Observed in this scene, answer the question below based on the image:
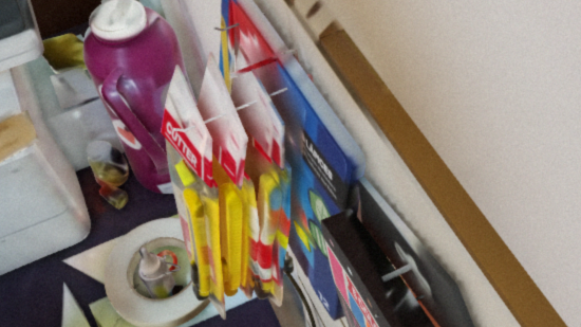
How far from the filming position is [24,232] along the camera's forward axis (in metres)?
0.80

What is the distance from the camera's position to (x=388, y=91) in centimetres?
28.0

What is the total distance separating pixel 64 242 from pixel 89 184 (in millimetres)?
99

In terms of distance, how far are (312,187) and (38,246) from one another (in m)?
0.59

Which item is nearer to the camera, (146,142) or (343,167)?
(343,167)

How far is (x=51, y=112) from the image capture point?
33.30 inches

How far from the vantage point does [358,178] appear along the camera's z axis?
12.02 inches

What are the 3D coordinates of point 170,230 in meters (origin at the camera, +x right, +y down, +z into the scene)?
(-0.150, 0.083, 0.843)

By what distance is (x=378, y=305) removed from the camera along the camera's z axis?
0.27m

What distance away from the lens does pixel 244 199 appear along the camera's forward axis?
0.37 meters

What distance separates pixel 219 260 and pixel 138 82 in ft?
1.22

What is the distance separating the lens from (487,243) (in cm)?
23.7

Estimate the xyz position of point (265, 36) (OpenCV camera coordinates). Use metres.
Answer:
(-0.013, -0.064, 0.341)

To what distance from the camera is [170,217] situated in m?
0.88

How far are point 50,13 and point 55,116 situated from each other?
31.7 cm

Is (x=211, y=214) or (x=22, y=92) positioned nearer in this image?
(x=211, y=214)

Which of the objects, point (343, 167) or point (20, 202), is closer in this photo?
point (343, 167)
